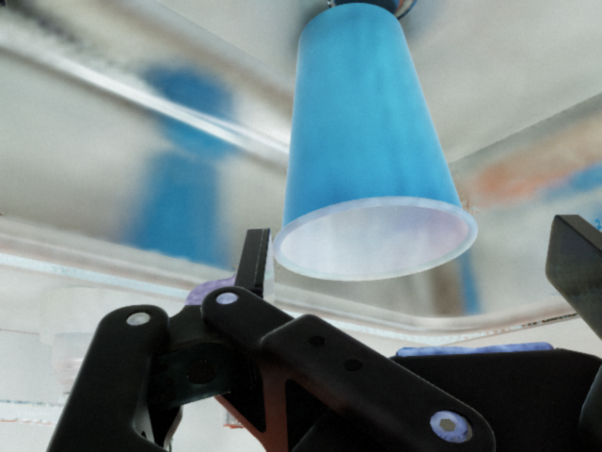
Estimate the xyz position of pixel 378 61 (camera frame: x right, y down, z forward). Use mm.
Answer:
(35, -73, 234)

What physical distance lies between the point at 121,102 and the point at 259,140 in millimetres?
86

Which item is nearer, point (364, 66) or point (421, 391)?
point (421, 391)

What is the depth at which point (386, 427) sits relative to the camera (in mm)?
74

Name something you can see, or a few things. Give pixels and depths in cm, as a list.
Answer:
- blue cup [382,160]: 20.4 cm

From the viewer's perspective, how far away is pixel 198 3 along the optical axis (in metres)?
0.250

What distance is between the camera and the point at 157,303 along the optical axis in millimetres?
294

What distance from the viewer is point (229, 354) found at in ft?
0.368

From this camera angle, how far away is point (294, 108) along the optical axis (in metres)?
0.250

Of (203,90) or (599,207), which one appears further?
(599,207)

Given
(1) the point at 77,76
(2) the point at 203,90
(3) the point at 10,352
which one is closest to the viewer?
(1) the point at 77,76

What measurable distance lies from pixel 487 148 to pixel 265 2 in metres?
0.204

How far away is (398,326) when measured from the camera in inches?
14.80

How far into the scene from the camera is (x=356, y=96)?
22.3cm

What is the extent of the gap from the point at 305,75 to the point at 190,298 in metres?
0.153

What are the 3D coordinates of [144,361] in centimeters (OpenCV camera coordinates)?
(-2.9, 2.5, 9.6)

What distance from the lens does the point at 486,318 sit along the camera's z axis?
0.392m

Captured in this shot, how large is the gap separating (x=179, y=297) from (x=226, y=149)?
0.294ft
